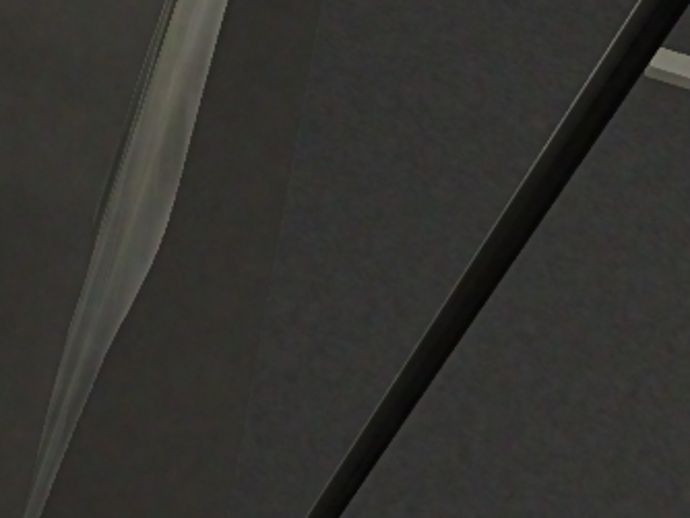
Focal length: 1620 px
measured distance the point at (327, 504) to the point at (629, 62) (inches):
22.4
lens-to-point at (629, 62) distance (inches):
36.2
distance from the point at (438, 360) to the point at (341, 479) (inches):
7.9
